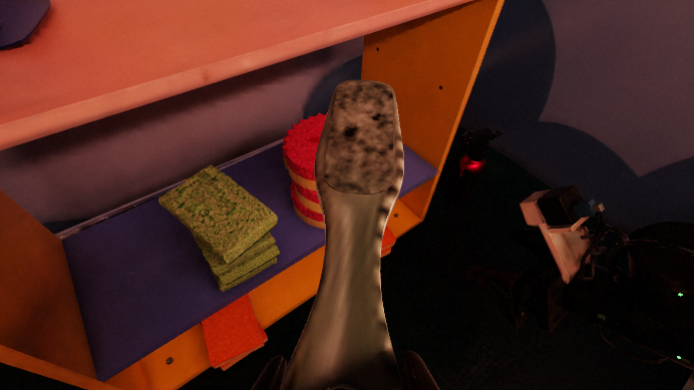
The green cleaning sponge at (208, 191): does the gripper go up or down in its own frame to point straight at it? down
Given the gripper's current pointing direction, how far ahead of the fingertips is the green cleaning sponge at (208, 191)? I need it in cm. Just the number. 26.5
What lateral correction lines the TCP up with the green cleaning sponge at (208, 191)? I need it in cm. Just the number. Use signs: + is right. -15.2
